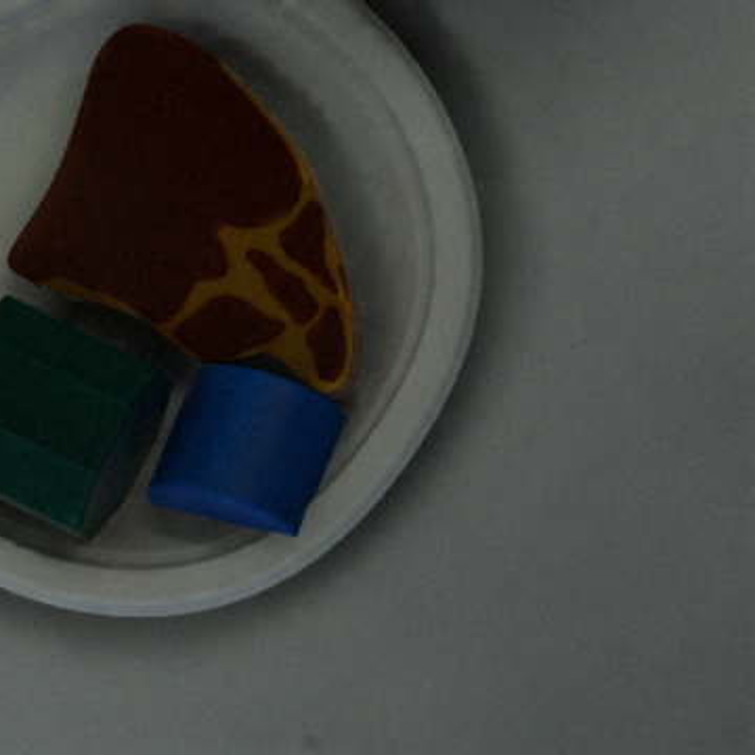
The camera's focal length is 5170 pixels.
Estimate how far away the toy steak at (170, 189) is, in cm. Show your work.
Real size ~ 7.1 cm
Edges: (69, 142), (352, 274)
Size in the image = sqrt((352 - 69)**2 + (274 - 142)**2) = 312 px
Depth = focal length * real size / size in the image = 5170 * 7.1 / 312 = 117.7 cm
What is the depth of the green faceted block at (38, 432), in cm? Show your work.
Real size ~ 4.1 cm
Edges: (5, 501), (88, 333)
Size in the image = sqrt((88 - 5)**2 + (501 - 333)**2) = 187 px
Depth = focal length * real size / size in the image = 5170 * 4.1 / 187 = 113.4 cm
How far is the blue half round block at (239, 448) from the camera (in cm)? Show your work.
Real size ~ 3.5 cm
Edges: (174, 423), (320, 481)
Size in the image = sqrt((320 - 174)**2 + (481 - 423)**2) = 157 px
Depth = focal length * real size / size in the image = 5170 * 3.5 / 157 = 115.3 cm
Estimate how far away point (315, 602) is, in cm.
113.6
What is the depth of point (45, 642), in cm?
114.5
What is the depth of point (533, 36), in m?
1.148
